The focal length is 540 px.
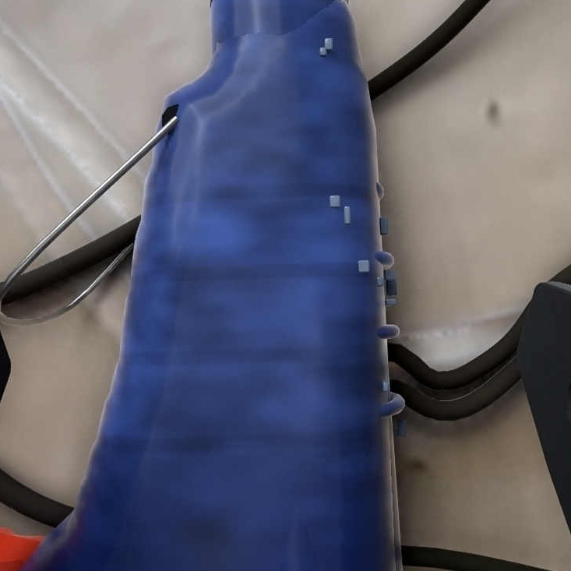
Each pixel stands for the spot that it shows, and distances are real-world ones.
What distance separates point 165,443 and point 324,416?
0.075ft

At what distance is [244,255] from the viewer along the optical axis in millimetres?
78

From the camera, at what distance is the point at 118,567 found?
7.5 centimetres

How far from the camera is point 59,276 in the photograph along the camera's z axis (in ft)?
0.35

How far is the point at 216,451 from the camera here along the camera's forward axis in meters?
0.08

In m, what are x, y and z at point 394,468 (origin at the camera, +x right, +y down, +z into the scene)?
(0.018, 0.030, 0.087)

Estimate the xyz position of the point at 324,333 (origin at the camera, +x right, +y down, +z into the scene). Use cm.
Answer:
(0.6, 0.7, 7.7)

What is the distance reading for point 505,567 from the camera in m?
0.10

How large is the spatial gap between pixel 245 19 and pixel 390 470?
0.244 ft

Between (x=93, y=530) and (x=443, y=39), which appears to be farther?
(x=443, y=39)

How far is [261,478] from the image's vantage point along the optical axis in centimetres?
7.6

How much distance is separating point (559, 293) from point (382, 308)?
2.5 cm

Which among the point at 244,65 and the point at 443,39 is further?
the point at 443,39

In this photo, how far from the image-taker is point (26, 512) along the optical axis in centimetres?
10.4

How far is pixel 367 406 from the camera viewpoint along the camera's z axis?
0.08 metres
